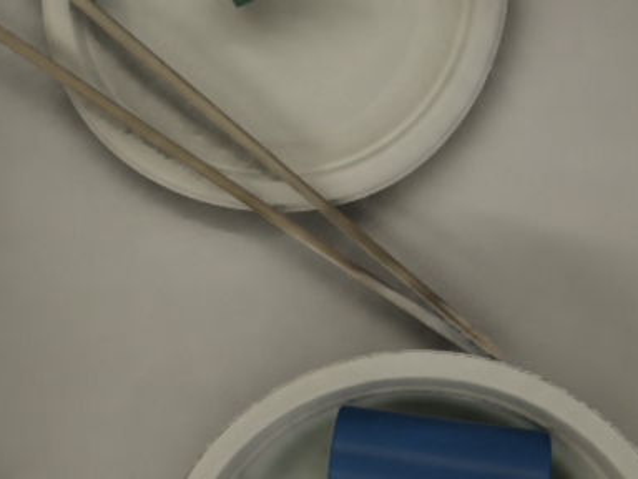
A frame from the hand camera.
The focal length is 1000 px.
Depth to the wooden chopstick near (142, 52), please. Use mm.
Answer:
320 mm
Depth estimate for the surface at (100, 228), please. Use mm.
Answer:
342 mm
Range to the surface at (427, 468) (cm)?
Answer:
27.2 cm
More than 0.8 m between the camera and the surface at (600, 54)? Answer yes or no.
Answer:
No
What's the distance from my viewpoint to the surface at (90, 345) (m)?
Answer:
0.341 m
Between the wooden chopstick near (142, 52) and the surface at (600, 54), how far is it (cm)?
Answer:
15.0 cm
